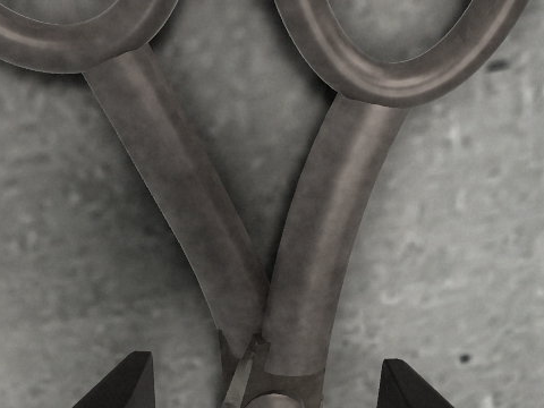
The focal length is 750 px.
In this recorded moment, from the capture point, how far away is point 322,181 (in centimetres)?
11.0

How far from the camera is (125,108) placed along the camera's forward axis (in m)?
0.104

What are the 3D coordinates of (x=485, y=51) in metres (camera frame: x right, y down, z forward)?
(0.028, -0.020, 0.101)

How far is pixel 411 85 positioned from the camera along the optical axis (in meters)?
0.103

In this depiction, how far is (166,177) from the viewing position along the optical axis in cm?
10.9

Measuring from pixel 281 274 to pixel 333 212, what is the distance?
0.045ft

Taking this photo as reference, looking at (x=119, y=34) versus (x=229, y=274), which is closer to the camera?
(x=119, y=34)

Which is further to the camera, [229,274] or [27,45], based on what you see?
[229,274]

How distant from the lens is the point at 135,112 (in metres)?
0.104

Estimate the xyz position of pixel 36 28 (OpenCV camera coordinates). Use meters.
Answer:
(-0.031, -0.023, 0.099)

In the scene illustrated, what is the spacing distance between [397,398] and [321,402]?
0.120 feet

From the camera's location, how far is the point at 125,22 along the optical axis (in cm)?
9.7

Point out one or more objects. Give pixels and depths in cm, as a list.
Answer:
- grey scissors [173, 161]: 10.8 cm

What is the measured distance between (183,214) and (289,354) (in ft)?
0.099

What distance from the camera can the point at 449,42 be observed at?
10.2 centimetres

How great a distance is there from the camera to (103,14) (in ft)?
0.326
